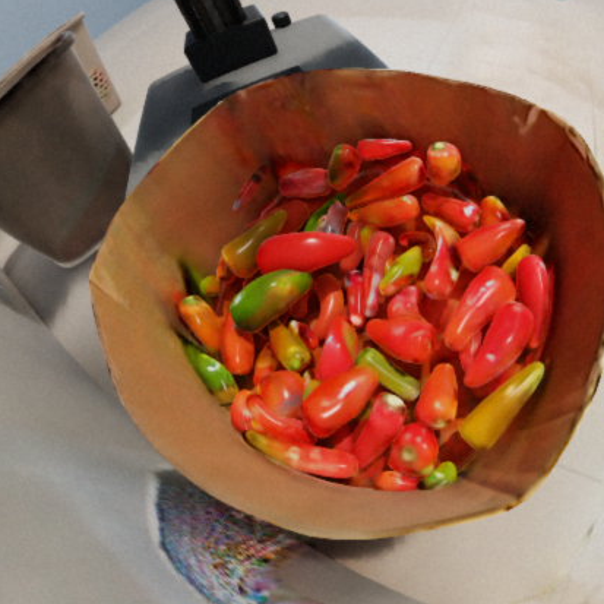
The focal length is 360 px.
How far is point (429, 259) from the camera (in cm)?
32.9
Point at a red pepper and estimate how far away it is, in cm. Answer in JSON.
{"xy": [506, 344], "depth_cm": 22.4}
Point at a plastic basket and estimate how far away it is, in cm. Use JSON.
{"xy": [34, 163], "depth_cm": 53.9}
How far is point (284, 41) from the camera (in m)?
0.600
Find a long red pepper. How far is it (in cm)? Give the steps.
Location: (325, 244)
Opposite edges: (256, 254), (355, 251)
Span in pixels = sqrt((355 - 256)^2 + (254 - 251)^2) = 99 px
Real span: about 9.4 cm
Depth = focal length * real span / span in pixels = 360 * 9.4 / 99 = 34.2 cm
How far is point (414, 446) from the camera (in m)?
0.242
